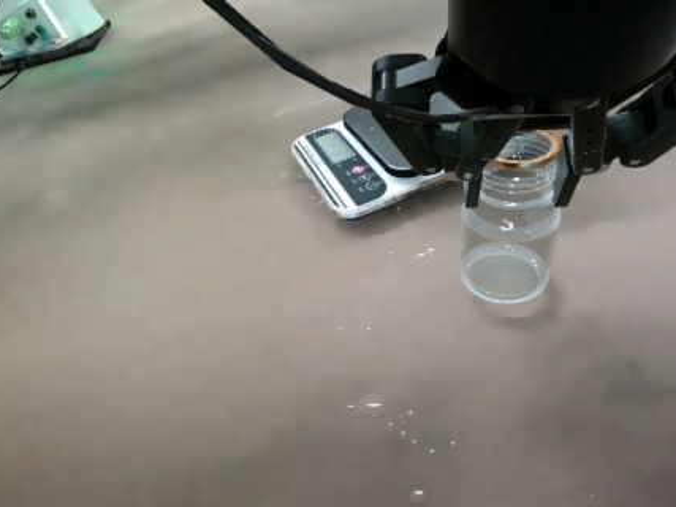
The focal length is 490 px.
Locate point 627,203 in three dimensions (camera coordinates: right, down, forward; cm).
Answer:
(21.4, -3.7, 37.2)

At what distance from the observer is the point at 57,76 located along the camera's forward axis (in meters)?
0.874

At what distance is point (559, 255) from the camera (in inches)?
13.68

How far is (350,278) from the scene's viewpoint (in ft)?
1.213

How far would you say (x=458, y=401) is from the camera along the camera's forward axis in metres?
0.283

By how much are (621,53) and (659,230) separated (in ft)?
0.848

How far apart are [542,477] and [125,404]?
253 mm

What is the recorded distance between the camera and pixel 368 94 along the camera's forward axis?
583 mm

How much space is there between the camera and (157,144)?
1.952ft

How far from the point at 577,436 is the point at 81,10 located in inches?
42.83

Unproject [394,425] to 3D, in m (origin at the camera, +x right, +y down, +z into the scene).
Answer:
(0.032, 0.097, 0.279)

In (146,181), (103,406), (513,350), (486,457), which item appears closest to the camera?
(486,457)

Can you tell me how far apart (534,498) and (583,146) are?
0.541 ft

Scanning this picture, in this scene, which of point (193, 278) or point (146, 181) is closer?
point (193, 278)

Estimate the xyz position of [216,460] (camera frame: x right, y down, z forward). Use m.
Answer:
(-0.071, 0.119, 0.283)

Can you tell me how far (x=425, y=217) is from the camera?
1.323ft

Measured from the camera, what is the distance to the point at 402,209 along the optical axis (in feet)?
1.365

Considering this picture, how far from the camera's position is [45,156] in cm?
63.6

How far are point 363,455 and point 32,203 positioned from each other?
48.6cm

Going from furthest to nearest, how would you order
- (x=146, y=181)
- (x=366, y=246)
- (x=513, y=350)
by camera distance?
(x=146, y=181)
(x=366, y=246)
(x=513, y=350)

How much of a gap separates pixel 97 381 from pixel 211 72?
53.7 cm

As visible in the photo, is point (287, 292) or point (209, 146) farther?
point (209, 146)
